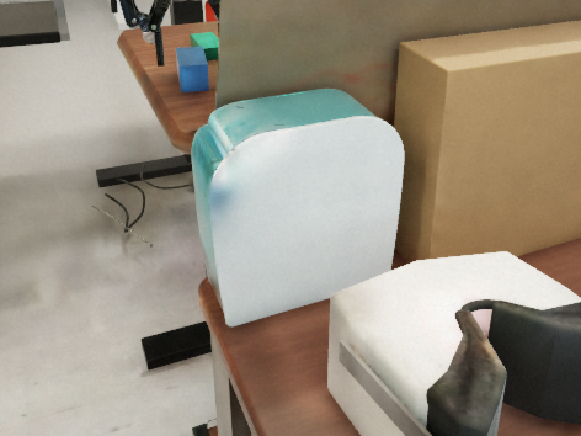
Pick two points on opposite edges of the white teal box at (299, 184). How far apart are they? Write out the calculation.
Actual size ≈ 19.1 cm
Edges: (285, 93), (319, 300)
Size in pixels = √((319 − 285)² + (300 − 93)²) = 210 px
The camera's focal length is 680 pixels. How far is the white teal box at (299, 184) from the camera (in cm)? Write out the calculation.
Depth = focal length × actual size ÷ size in pixels = 680 × 19.1 ÷ 210 = 61.8 cm
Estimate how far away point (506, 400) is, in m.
0.501
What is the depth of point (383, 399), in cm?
43.1
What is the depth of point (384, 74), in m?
0.646
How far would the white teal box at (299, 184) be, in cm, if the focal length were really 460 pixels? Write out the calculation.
Depth = focal length × actual size ÷ size in pixels = 460 × 19.1 ÷ 210 = 41.8 cm
